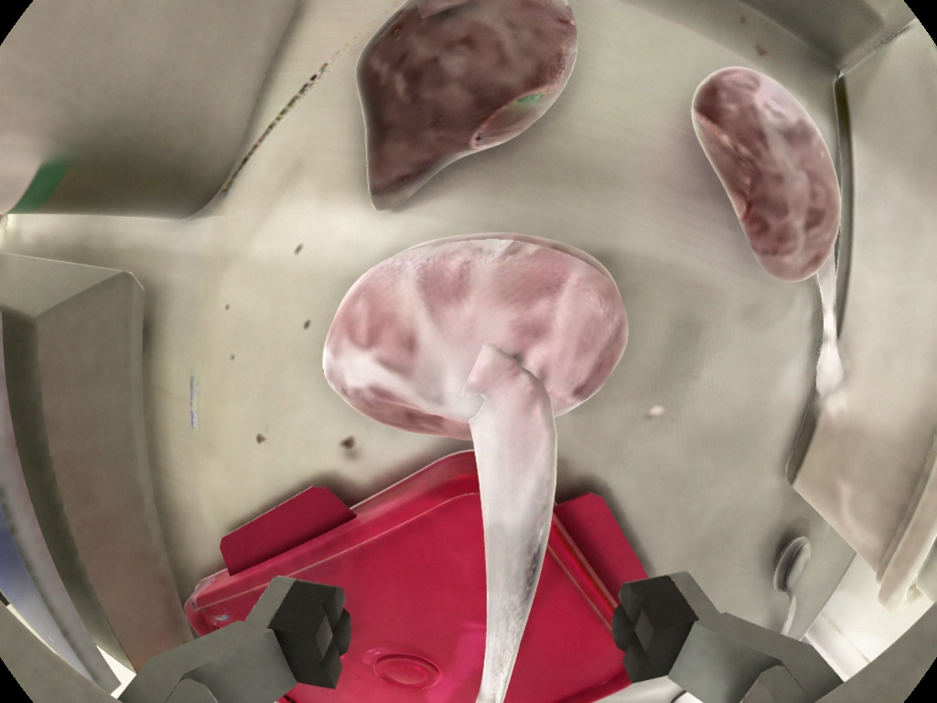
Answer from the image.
Report the distance the point at column 367, row 114 lies ahead of the fingertips along the gripper's heading.

Approximately 76 millimeters

Report the distance the metal spoon located at column 795, row 566 lies ahead of the fingertips along the gripper's heading.

Approximately 97 millimeters

Report the distance the point at column 190, row 568 lies ahead of the fingertips along the gripper's heading.

Approximately 111 millimeters

Report the distance the point at column 832, row 427 lies ahead of the fingertips along the gripper's heading.

Approximately 72 millimeters

left or right of the jaws: the metal spoon located at column 795, row 566

Right

